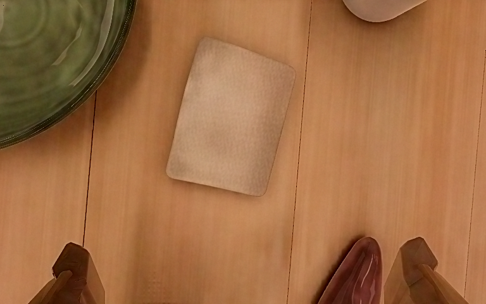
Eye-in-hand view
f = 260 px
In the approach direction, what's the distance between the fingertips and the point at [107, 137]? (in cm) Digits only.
11.0
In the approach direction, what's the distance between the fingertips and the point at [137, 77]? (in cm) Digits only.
13.3
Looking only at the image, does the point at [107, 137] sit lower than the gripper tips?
no
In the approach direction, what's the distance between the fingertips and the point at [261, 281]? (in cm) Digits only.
6.5
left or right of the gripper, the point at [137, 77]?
left
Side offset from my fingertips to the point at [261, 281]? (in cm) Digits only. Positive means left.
-1.4
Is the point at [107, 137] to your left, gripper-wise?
yes
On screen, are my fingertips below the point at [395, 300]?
no
